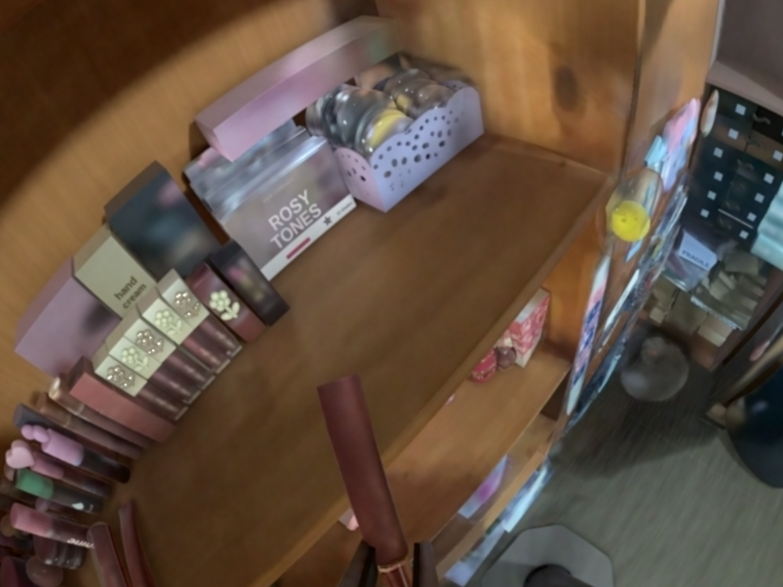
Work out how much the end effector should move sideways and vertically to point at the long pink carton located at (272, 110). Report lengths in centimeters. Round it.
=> 12 centimetres to the left, 31 centimetres up
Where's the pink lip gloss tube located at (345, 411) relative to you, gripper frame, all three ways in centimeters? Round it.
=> 3 centimetres to the left, 7 centimetres up, 2 centimetres forward
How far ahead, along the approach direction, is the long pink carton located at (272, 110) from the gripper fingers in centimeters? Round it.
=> 10 centimetres
